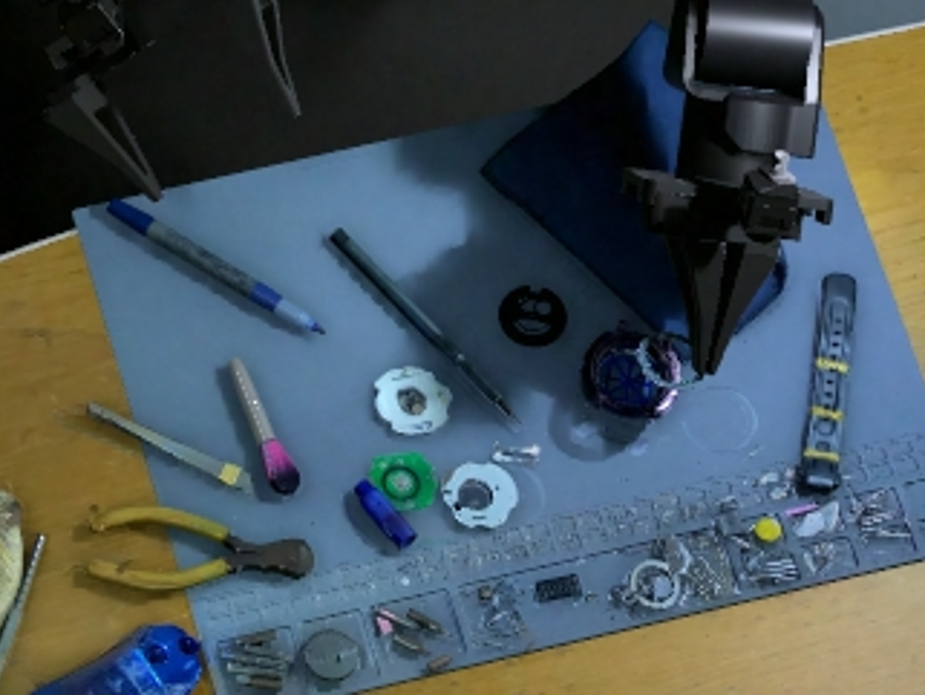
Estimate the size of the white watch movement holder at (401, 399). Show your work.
Actual size ≈ 4.2 cm
Edges: (374, 400), (452, 400)
Apparent size = 452 - 374 = 78 px
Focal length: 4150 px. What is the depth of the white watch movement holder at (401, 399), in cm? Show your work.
Depth = focal length · actual size / apparent size = 4150 · 4.2 / 78 = 223.5 cm
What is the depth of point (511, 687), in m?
2.179
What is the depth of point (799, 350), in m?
2.288
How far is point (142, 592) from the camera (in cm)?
220.1
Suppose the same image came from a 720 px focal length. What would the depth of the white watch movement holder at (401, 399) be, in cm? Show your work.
Depth = focal length · actual size / apparent size = 720 · 4.2 / 78 = 38.8 cm
